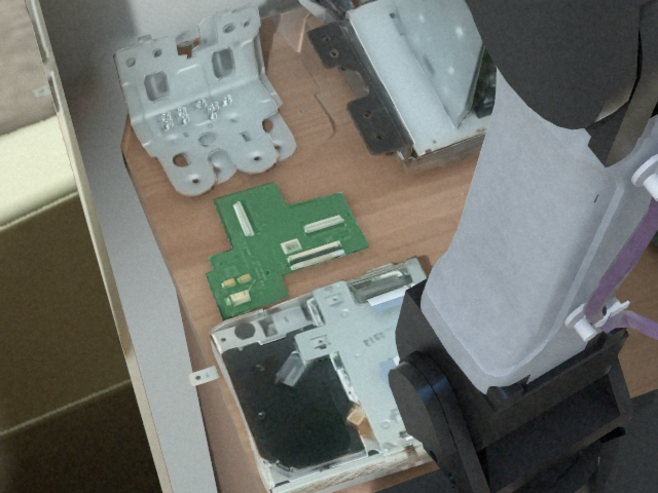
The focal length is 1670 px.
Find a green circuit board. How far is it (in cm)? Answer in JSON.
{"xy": [249, 229], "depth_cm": 114.1}
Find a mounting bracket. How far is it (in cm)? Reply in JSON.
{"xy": [191, 81], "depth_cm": 121.1}
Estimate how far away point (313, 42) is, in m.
1.18
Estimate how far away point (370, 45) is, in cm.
118.4
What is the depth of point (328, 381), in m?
1.04
